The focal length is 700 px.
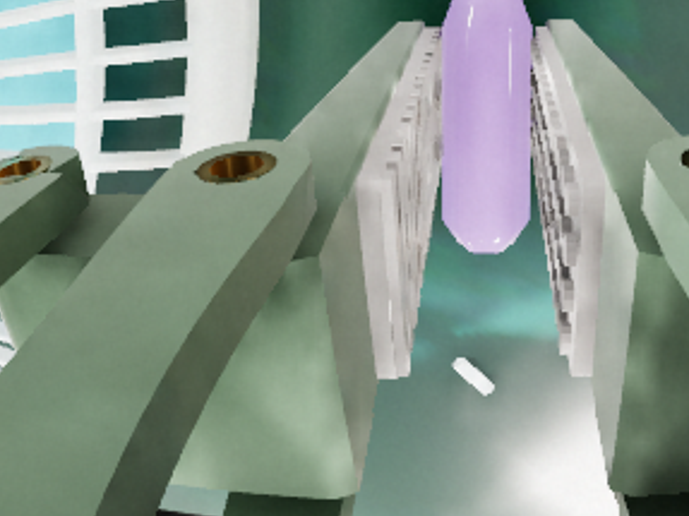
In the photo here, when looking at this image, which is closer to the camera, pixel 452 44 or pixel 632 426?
pixel 632 426

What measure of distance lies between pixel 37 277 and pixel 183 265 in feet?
0.069

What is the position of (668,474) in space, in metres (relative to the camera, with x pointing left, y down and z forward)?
(-0.026, 0.018, 0.052)

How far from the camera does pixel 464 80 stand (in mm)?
111

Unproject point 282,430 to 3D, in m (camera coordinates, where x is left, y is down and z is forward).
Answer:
(0.005, 0.014, 0.055)

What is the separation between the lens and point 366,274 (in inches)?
2.52

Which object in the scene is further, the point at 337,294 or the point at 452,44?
the point at 452,44

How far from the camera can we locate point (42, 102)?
13.7cm

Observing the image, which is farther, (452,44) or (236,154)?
(452,44)

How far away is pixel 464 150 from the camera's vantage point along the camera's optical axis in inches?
4.58

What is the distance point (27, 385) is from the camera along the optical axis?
3.0 cm

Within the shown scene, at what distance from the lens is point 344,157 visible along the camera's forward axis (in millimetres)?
63

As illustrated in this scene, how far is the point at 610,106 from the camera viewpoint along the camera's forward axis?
69 mm

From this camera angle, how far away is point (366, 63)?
92mm

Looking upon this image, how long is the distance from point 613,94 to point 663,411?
39 millimetres

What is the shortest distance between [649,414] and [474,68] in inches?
2.92
